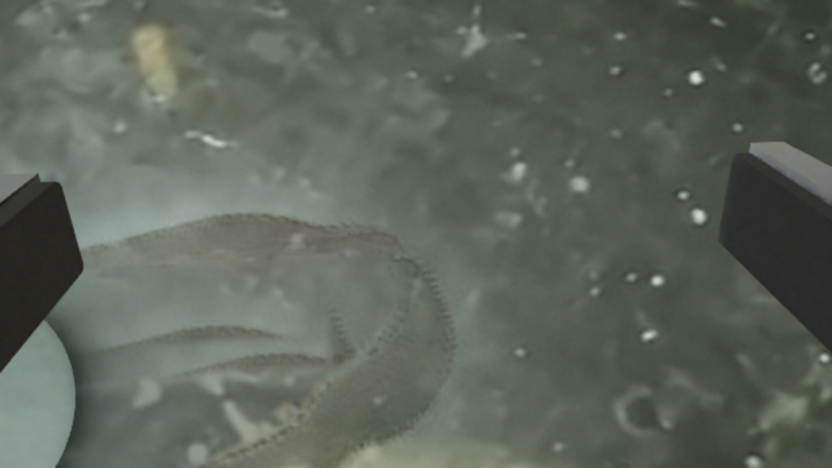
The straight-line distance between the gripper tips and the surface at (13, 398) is thirteen centimetres.
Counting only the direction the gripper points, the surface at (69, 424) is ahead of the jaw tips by eight centimetres.
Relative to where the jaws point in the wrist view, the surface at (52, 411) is nine centimetres down.
